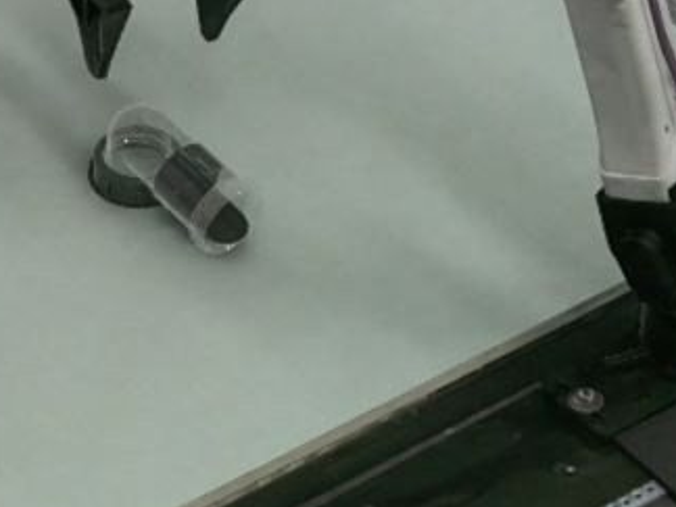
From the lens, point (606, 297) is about 3.04 metres away.
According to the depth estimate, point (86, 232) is 3.06 metres from the camera.
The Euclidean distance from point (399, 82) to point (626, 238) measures 0.37 metres.
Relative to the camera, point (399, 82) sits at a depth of 3.19 metres.
